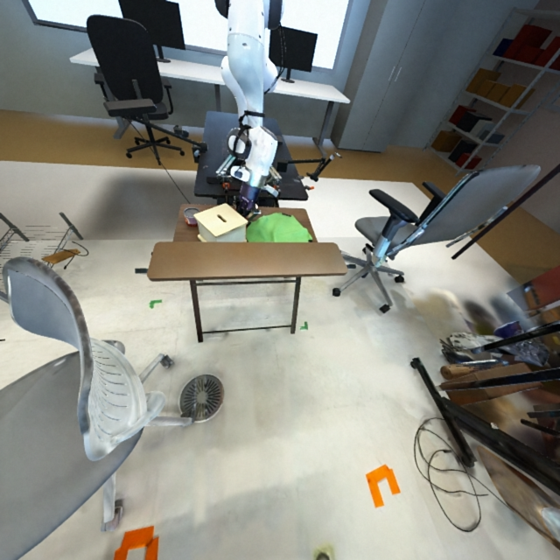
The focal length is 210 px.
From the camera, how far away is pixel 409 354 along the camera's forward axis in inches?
57.12

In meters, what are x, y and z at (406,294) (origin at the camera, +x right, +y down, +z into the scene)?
(1.096, 0.125, 1.796)

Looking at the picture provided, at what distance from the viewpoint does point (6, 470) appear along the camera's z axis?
1.879 feet

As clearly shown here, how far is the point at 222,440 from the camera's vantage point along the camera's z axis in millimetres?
1029

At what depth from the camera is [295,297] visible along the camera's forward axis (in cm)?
129.9

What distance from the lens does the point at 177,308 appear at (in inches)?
56.12

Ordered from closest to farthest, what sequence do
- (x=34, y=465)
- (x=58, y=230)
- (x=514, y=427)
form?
(x=34, y=465), (x=514, y=427), (x=58, y=230)

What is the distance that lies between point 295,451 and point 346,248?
5.449 feet

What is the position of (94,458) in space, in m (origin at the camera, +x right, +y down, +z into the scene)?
(-0.426, 0.408, 0.474)

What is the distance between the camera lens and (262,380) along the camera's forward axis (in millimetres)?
1223

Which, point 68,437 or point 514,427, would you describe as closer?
point 68,437

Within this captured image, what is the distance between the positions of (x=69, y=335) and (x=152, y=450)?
30.64 inches

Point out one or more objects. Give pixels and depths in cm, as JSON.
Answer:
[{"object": "grey chair", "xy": [80, 423], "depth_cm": 38.9}]

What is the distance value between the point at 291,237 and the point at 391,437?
47.66 inches

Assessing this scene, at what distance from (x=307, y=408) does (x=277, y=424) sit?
0.609 ft

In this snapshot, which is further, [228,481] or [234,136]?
[228,481]

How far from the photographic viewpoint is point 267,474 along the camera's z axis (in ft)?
3.20

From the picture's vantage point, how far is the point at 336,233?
86.34 inches
